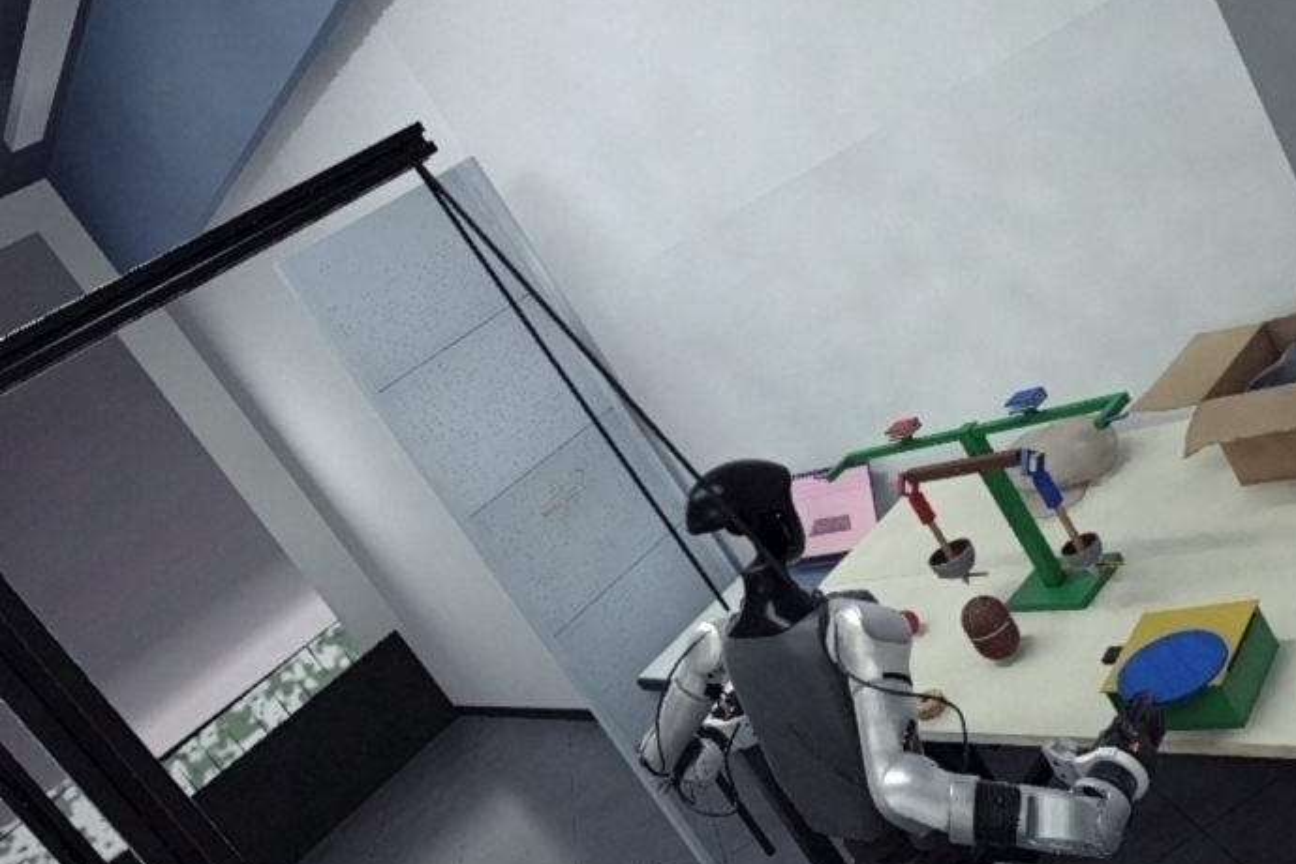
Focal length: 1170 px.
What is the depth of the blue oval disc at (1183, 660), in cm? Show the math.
Actual span ~ 12.9 cm
Opposite edges: (1119, 693), (1224, 641)
Apparent span = sqrt((1224 - 1119)**2 + (693 - 641)**2) = 117 px
Depth = focal length * actual span / apparent span = 1170 * 12.9 / 117 = 129.0 cm
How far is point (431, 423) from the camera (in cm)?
272.2
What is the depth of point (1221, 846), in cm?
223.8
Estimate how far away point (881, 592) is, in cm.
216.1
